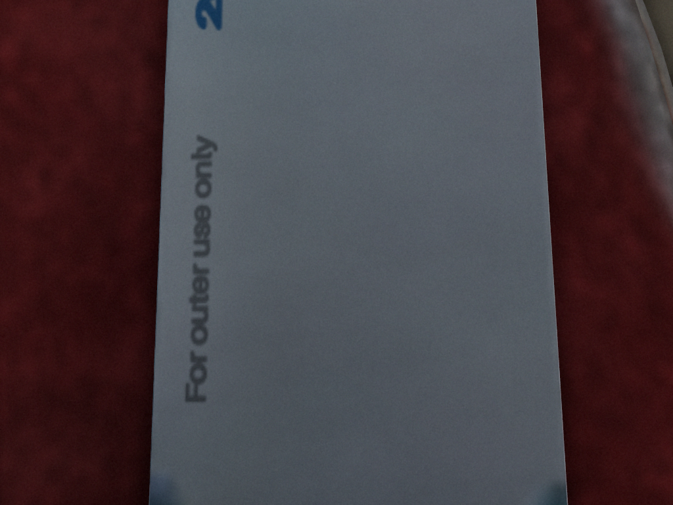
What's the z-distance of the spot at pixel (58, 94) from the camera? No need to be exact.
Answer:
~14 cm
What's the z-distance of the spot at pixel (4, 253) from the camera? No need to be exact.
Answer:
~14 cm
What's the z-distance of the spot at pixel (507, 152) from the camera? No need to be exact.
Answer:
~12 cm
What's the z-distance of the spot at pixel (30, 368) from the camera? No need to be exact.
Answer:
~13 cm
